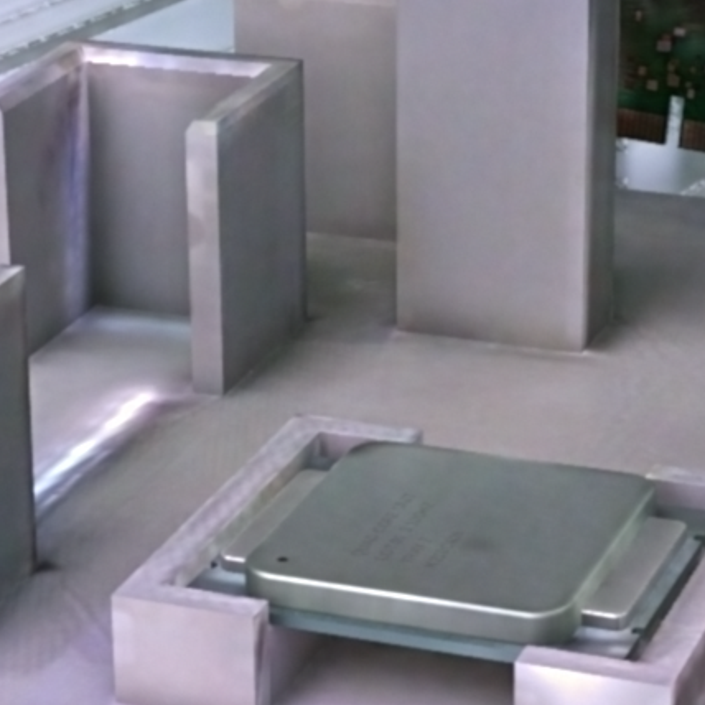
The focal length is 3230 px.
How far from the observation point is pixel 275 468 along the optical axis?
0.399m

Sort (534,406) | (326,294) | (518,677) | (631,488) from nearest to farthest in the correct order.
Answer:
1. (518,677)
2. (631,488)
3. (534,406)
4. (326,294)

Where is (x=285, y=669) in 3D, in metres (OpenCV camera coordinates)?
(-0.008, 0.036, 0.372)

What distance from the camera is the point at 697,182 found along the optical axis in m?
0.574

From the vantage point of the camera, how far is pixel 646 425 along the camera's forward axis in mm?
447

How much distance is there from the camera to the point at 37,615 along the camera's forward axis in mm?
391

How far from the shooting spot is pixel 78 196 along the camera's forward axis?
19.00 inches

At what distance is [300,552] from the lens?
37.1cm

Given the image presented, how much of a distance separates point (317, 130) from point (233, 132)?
70 mm

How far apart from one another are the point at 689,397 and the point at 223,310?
0.219 ft

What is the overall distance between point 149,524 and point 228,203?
56 millimetres

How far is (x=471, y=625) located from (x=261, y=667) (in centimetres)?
2.5

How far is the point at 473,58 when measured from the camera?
46.3cm

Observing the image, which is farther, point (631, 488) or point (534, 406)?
point (534, 406)

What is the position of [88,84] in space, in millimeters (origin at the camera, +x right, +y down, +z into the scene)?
(-39, -40, 481)

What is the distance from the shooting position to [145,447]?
0.441 meters
